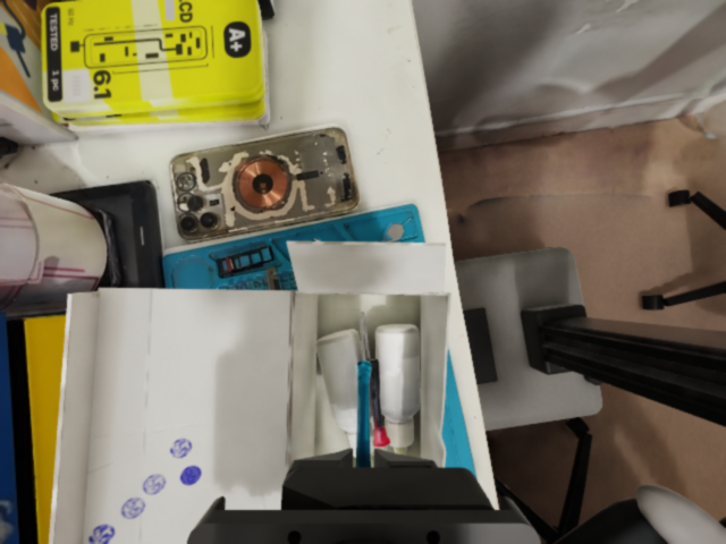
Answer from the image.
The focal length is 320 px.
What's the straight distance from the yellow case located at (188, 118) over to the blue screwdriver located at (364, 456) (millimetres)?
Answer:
Around 290mm.
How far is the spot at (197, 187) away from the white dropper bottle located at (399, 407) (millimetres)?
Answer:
Looks like 250mm.
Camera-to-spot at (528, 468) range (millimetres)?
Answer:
About 1035mm from the camera.
